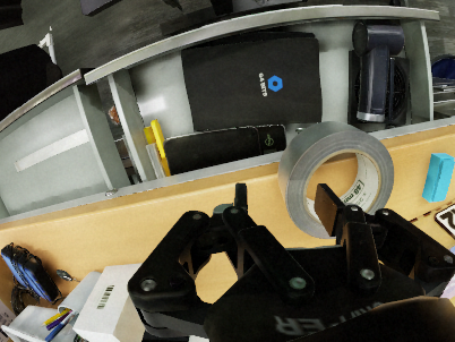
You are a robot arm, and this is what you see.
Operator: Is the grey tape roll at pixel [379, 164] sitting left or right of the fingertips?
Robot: Hmm, right.
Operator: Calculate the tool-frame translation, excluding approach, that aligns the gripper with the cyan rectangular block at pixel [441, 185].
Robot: The in-plane displacement from the gripper axis to the cyan rectangular block at pixel [441, 185] amounts to 9.3 in to the right and 1.0 in down.
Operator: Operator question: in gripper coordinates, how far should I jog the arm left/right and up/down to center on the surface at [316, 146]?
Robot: To center the surface at [316, 146] on the tool axis, the gripper moves 1.4 in to the right and 1.0 in up.
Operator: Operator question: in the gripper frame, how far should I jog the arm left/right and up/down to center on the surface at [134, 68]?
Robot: To line the gripper up with the surface at [134, 68] in its own frame, it should move 8.0 in to the left and 4.6 in up.
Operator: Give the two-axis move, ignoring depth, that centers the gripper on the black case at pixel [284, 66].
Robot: Approximately 1.5 in to the right and 4.1 in up.
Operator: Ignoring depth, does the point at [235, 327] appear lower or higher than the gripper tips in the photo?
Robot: The point at [235, 327] is lower in the photo.
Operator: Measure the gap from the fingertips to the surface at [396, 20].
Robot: 16.0 in.
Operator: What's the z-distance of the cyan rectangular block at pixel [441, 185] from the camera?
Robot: Around 9.3 in.
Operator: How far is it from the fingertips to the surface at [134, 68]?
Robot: 13.1 in.
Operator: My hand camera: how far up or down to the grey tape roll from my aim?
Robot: Moving 0.4 in up aligns it.
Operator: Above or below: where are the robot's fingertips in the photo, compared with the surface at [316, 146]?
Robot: In the photo, the robot's fingertips are below the surface at [316, 146].
